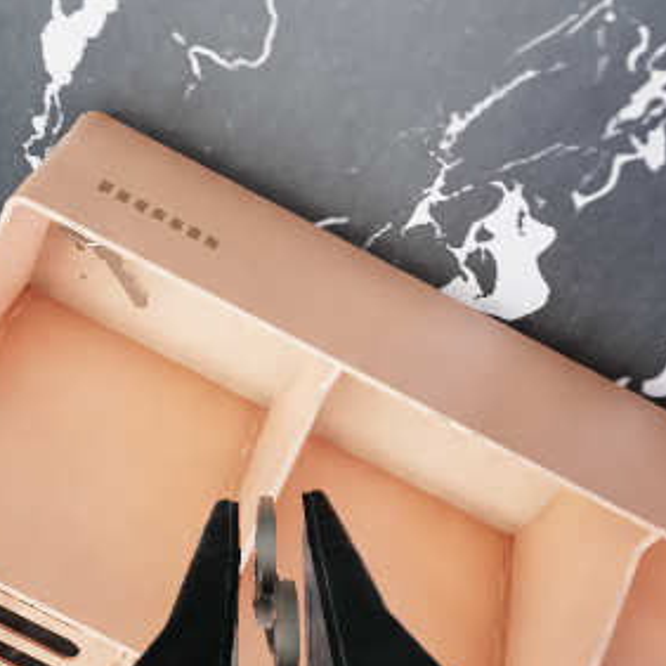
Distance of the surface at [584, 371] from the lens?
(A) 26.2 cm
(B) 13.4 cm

A

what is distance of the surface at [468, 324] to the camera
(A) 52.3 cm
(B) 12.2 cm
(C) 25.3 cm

C

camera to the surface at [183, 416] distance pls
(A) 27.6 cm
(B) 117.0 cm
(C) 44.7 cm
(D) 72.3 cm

A

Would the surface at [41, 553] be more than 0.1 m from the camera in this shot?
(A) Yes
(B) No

A

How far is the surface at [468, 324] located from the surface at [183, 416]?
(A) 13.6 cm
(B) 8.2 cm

B

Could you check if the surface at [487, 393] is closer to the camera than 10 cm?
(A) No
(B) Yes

A

